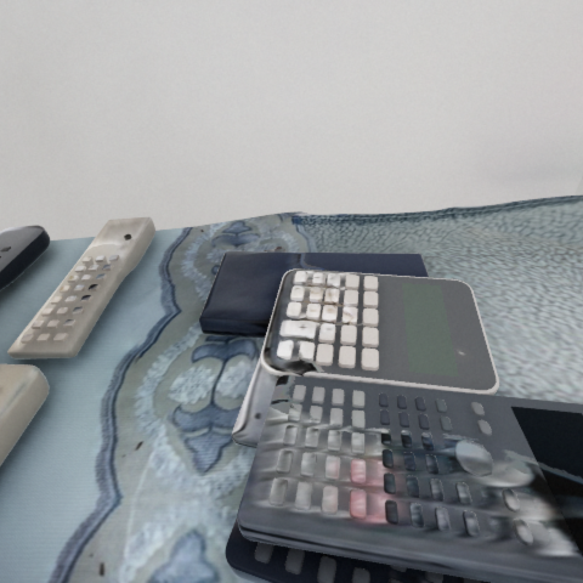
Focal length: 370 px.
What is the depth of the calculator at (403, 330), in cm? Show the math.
Actual size ≈ 11.7 cm
Edges: (271, 319), (487, 338)
Size in the image = √((487 − 271)² + (338 − 319)²) = 217 px
Depth = focal length × actual size / size in the image = 370 × 11.7 / 217 = 19.9 cm
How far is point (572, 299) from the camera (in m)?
0.25
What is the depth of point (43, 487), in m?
0.17
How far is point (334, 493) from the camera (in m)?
0.13
